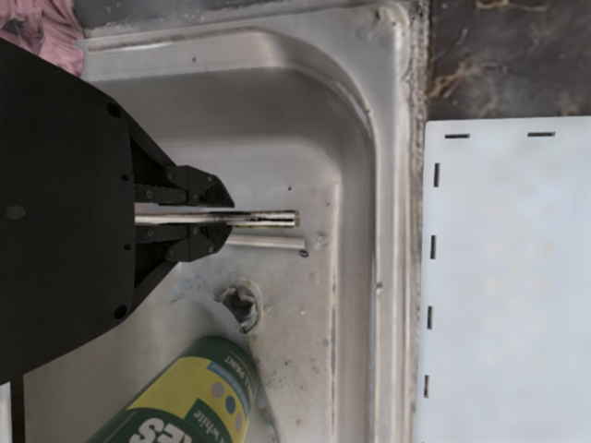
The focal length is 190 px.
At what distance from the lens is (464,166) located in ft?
0.45

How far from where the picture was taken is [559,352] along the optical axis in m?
0.13

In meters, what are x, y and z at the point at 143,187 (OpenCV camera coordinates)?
(-0.069, -0.015, 0.088)

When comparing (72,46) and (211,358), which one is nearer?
(72,46)

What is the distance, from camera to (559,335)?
0.13m

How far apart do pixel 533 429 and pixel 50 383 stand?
0.47 m

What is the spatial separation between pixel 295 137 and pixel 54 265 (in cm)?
26.3

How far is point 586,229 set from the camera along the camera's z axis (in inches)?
5.08

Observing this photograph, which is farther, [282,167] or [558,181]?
[282,167]

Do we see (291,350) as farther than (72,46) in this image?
Yes

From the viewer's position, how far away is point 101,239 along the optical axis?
2.37 inches

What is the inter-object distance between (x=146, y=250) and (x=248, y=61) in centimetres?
15.9

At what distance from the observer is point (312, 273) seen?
0.29m

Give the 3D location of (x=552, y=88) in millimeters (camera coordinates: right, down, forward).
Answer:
(172, -89, 131)

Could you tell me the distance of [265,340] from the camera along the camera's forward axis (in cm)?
31.0

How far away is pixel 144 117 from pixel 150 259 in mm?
221

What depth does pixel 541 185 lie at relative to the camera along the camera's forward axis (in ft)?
0.43

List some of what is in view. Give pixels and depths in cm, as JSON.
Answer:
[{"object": "pole", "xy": [235, 238], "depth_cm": 29.4}]
